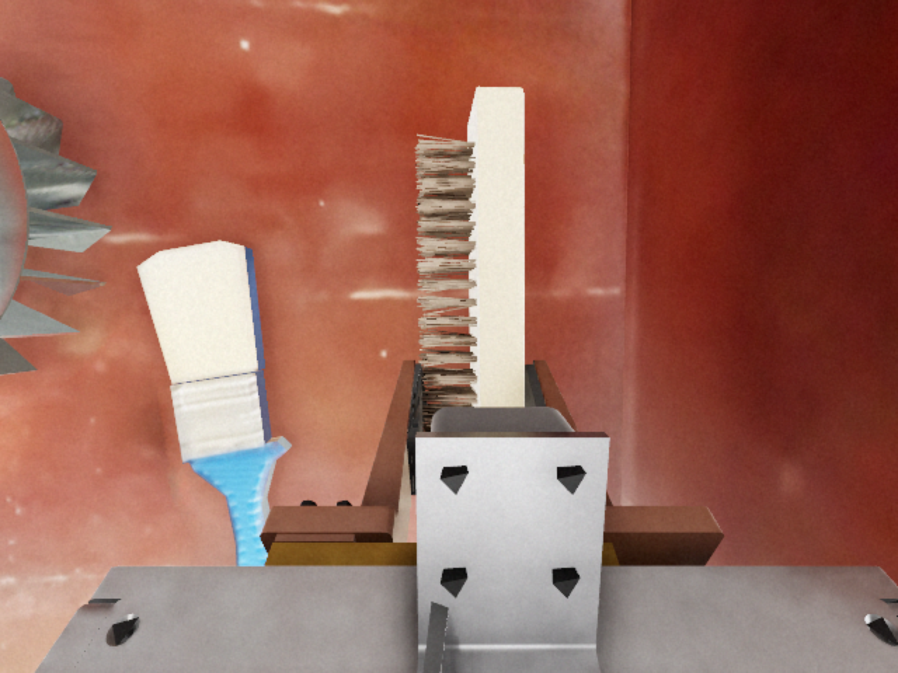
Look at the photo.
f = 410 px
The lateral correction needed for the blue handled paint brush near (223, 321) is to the left.
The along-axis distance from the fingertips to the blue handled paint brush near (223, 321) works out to 1.3 inches.
